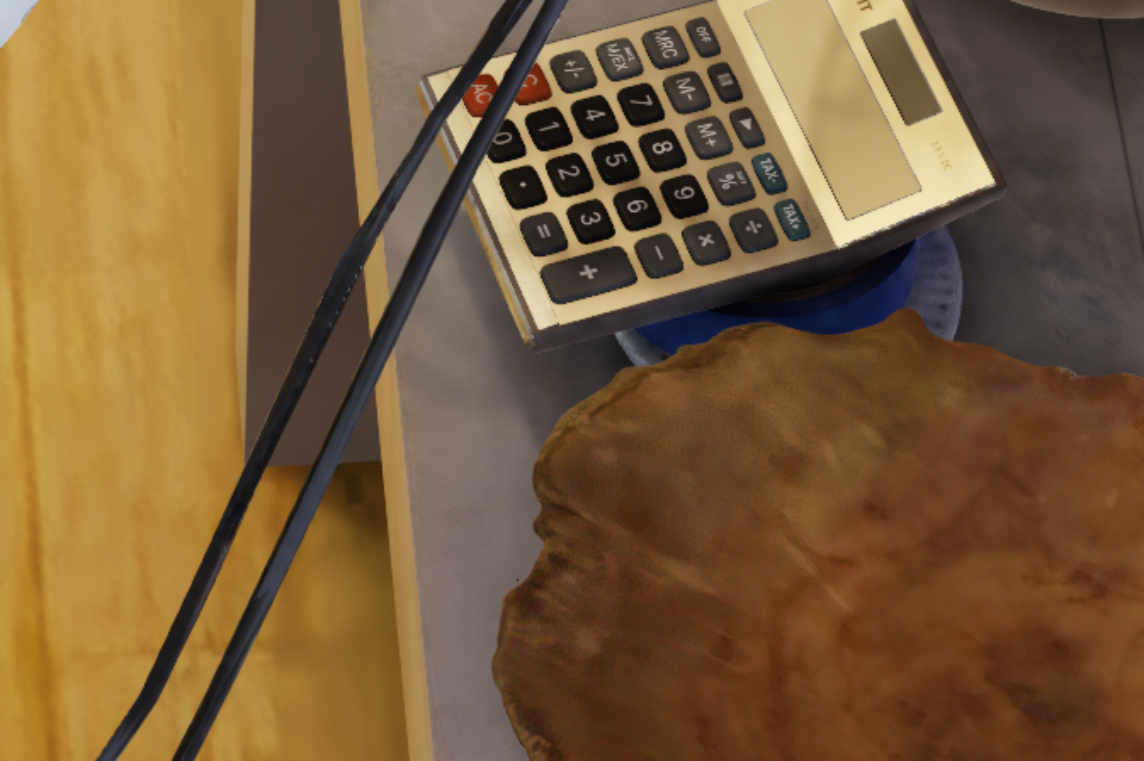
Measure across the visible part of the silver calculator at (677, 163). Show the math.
Physical size ≈ 14.4 cm
Endpoints: (476, 229), (950, 74)
Size in the image = √((950 − 476)² + (229 − 74)²) = 499 px
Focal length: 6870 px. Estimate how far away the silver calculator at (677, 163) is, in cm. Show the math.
Distance = focal length × physical size / size in the image = 6870 × 14.4 / 499 = 198.3 cm
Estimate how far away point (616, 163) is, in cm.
195.6
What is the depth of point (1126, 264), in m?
2.013
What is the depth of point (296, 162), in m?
2.729
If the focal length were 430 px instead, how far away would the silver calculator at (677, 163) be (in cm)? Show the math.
Distance = focal length × physical size / size in the image = 430 × 14.4 / 499 = 12.4 cm
